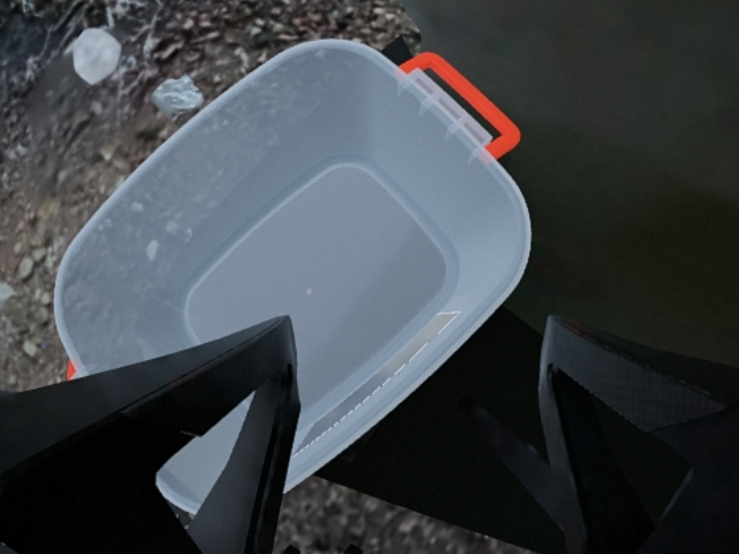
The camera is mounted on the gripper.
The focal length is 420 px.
Move the end effector until it points at pixel (176, 511) — how far in each direction, sideways and vertical in mm? 233 left, 312 down
Move the end effector until it points at pixel (73, 371) — how far in each direction, sideways and vertical in mm? 233 left, 108 down
Move the end effector until it points at pixel (544, 496) — how far in each direction, sideways and vertical in mm? 159 right, 369 down
Left or right: which way must the jaws travel to line up with the clear plastic storage container @ (347, 223)? left
